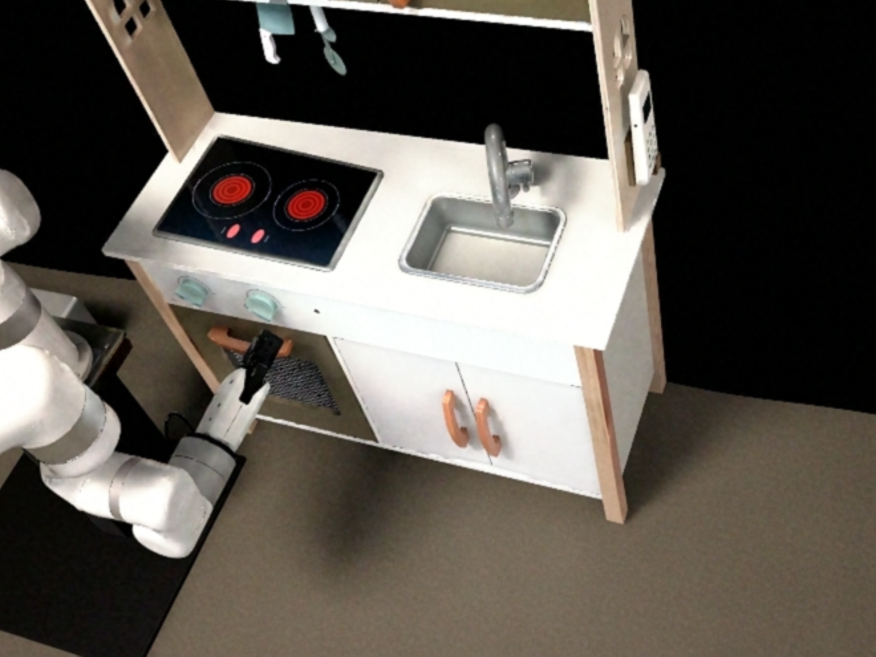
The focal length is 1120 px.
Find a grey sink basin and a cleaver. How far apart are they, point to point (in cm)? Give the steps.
Grey sink basin: at (461, 235), depth ~ 149.9 cm
Cleaver: at (276, 23), depth ~ 140.2 cm
Offset across the image ~ 34.7 cm
Depth offset = 149.9 - 140.2 = 9.7 cm
Straight-line distance = sqrt(offset across the image**2 + depth offset**2) = sqrt(34.7**2 + 9.7**2) = 36.0 cm
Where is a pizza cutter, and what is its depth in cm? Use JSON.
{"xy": [332, 56], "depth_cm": 141.1}
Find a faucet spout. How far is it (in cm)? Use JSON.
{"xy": [497, 175], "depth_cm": 130.5}
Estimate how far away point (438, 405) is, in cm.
158.9
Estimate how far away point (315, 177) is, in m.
1.534
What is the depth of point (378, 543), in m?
1.724
